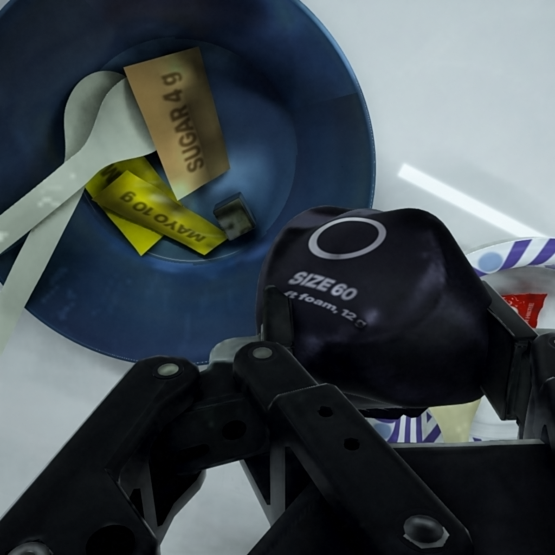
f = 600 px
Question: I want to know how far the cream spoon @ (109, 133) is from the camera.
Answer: 11.2 in.

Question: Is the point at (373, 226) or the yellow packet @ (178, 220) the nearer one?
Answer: The point at (373, 226).

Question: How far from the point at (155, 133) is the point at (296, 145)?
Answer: 2.8 in.

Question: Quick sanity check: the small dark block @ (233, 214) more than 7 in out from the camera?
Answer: Yes.

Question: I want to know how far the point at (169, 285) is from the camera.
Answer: 12.4 in.

